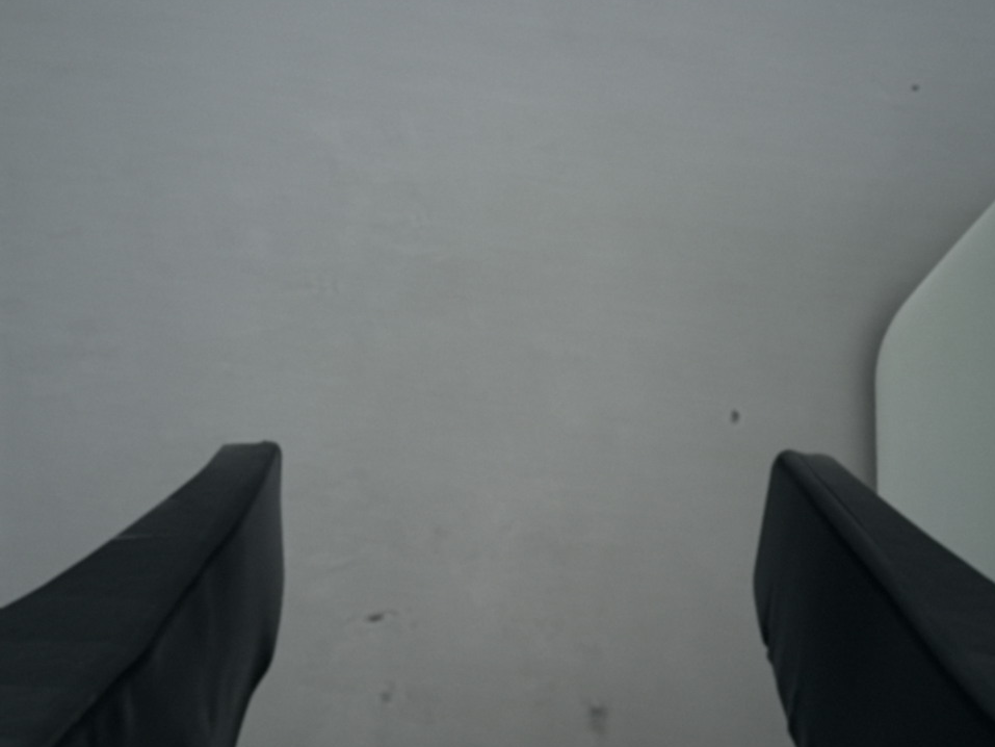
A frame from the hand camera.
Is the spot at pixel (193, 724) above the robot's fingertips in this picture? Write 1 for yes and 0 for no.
0
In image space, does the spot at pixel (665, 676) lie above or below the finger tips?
Below
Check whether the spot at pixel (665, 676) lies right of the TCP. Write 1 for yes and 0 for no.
1
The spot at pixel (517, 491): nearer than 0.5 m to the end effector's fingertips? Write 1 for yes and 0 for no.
1
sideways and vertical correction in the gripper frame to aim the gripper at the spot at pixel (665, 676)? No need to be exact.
Right by 0.04 m, down by 0.16 m
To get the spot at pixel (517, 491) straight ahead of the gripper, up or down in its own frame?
Down
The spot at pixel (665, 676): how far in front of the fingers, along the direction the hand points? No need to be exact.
Roughly 0.15 m
